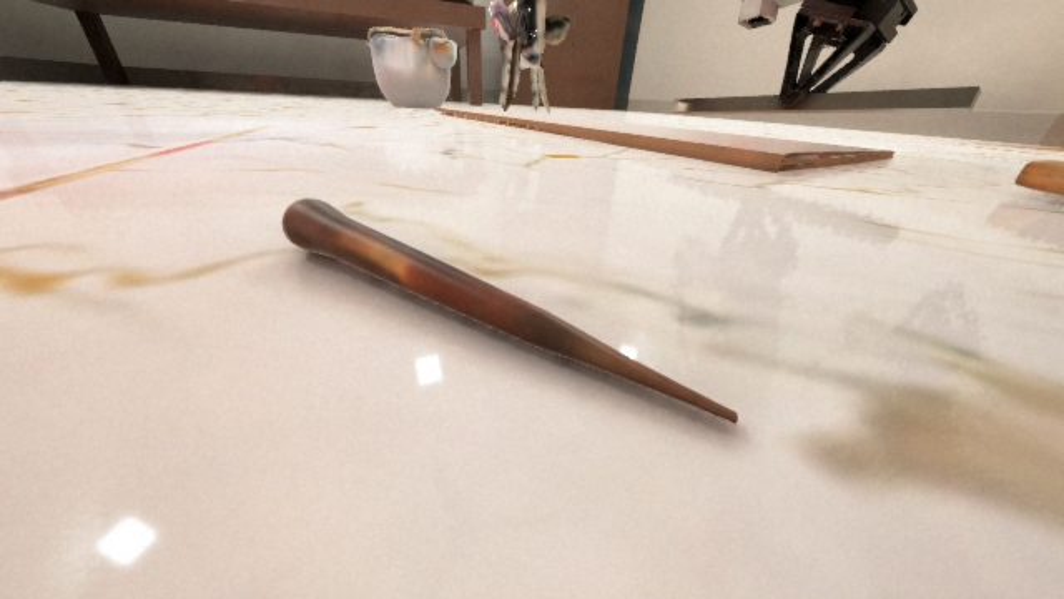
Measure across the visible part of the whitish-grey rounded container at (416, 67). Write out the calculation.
Physical size ≈ 20.2 cm
Edges: (374, 66), (450, 69)
Size in pixels = √((450 - 374)² + (69 - 66)²) = 76 px
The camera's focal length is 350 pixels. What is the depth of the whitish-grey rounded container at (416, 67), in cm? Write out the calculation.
Depth = focal length × physical size / size in pixels = 350 × 20.2 / 76 = 93.0 cm
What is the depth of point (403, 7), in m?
1.442
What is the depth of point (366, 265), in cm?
7.9
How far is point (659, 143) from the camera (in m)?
0.350
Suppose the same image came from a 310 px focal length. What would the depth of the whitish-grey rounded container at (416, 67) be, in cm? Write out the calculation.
Depth = focal length × physical size / size in pixels = 310 × 20.2 / 76 = 82.4 cm
